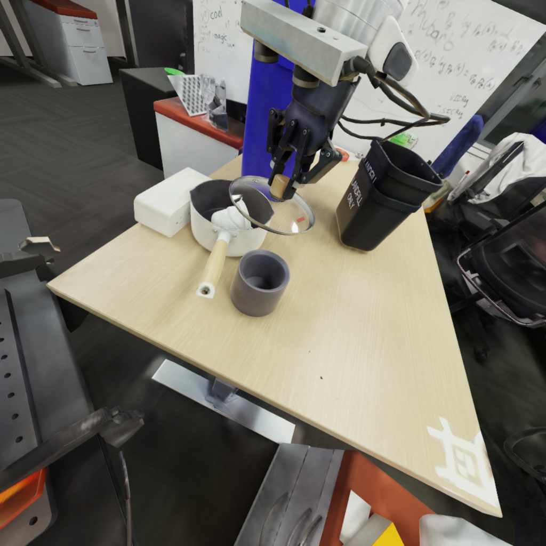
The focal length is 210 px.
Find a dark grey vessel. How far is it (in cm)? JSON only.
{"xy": [253, 296], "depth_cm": 31.9}
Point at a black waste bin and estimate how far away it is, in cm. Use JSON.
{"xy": [362, 216], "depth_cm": 47.7}
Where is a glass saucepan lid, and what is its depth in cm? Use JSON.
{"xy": [247, 199], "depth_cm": 34.5}
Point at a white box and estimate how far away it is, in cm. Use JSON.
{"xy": [163, 212], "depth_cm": 38.2}
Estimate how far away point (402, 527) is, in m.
0.392
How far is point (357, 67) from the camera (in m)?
0.165
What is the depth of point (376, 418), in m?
0.321
